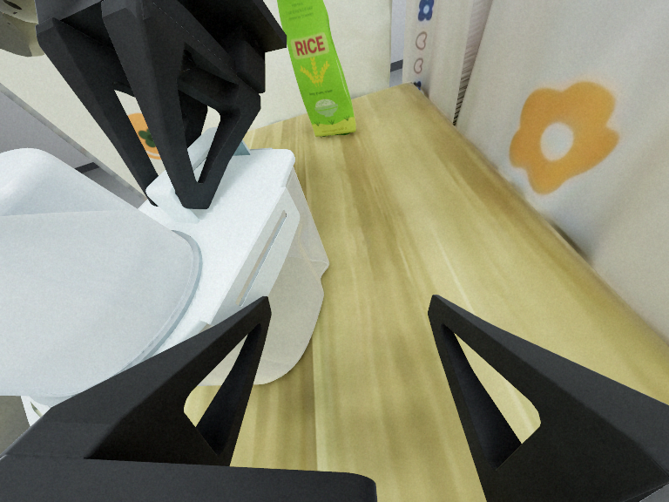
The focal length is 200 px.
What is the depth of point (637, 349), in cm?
16.6
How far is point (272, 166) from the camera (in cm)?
14.2
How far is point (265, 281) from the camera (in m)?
0.116
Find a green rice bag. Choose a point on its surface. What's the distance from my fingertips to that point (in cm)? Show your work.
Where the fingertips would meet: pixel (347, 305), depth ≈ 11.4 cm
Green rice bag: pixel (319, 67), depth ≈ 34.4 cm
Ahead = object depth - fingertip depth = 34.4 - 11.4 = 23.0 cm
Right of the fingertips ≈ -3.3 cm
Down from the fingertips ≈ -33.8 cm
Total distance = √(ahead² + right² + down²) = √(23.0² + (-3.3)² + (-33.8)²) = 41.0 cm
